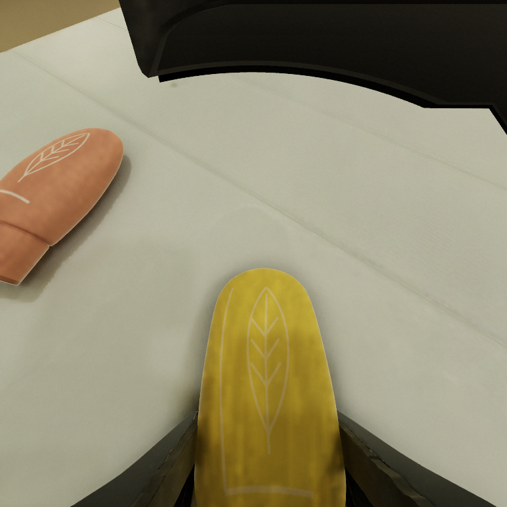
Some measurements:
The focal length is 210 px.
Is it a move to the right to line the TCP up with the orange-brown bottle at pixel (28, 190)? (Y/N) N
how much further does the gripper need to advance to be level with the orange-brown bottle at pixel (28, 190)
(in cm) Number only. 2.3
